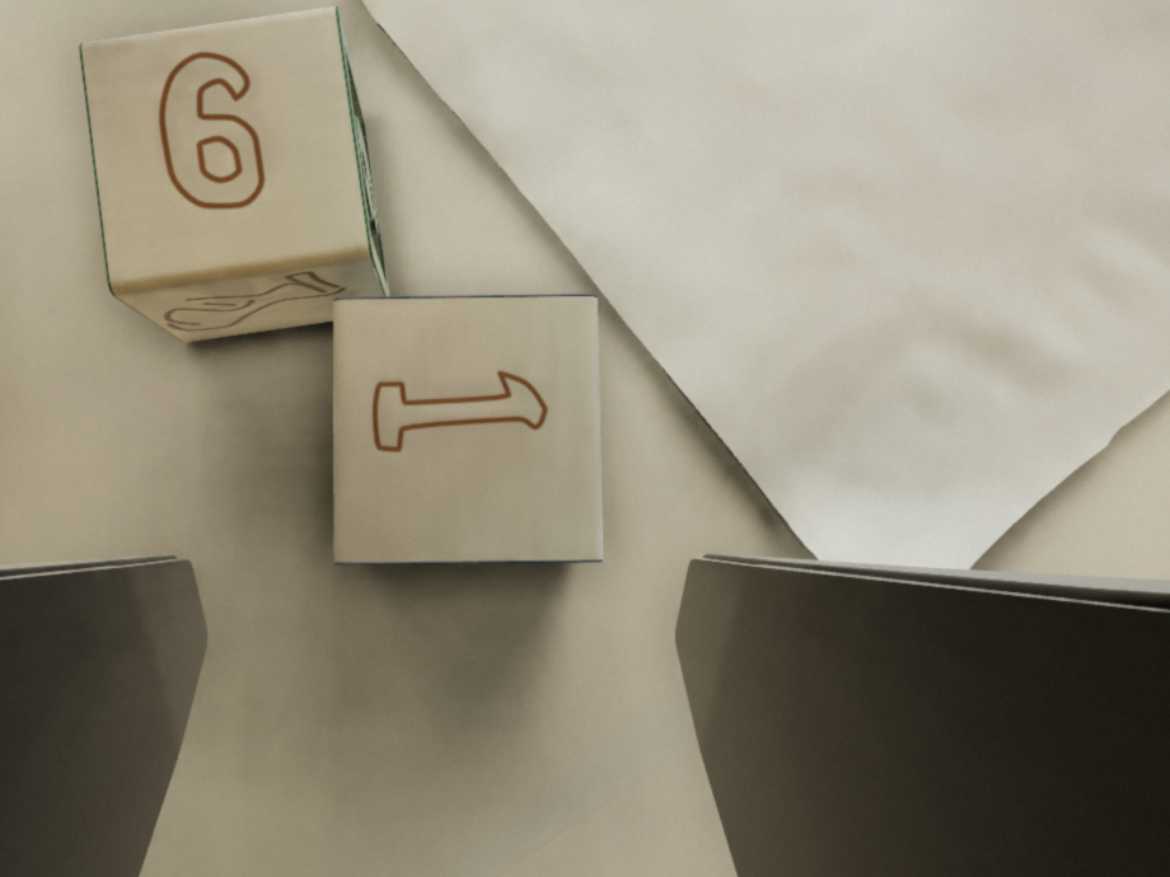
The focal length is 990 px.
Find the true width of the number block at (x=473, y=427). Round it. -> approx. 0.03 m
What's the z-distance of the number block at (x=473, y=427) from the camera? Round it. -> approx. 0.11 m
